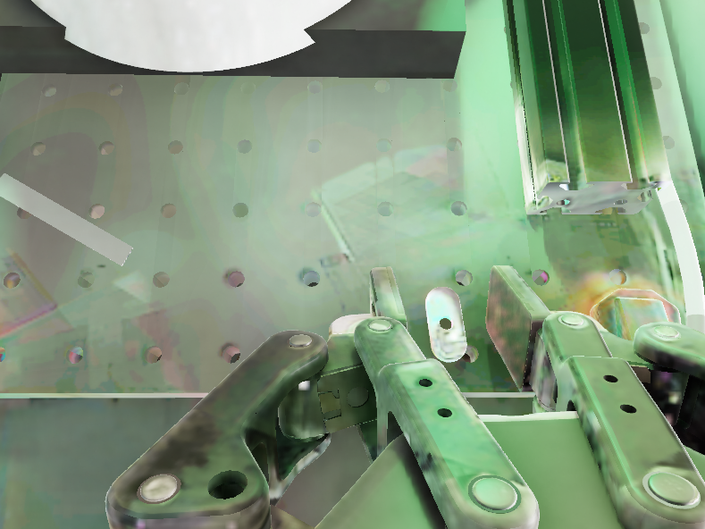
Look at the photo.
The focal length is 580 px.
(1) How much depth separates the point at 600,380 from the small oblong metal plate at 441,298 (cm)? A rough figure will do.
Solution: 8
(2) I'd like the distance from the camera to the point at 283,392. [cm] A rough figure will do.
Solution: 11
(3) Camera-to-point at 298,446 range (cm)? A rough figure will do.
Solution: 13
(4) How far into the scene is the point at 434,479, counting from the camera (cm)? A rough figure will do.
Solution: 8
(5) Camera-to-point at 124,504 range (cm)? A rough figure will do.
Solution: 8
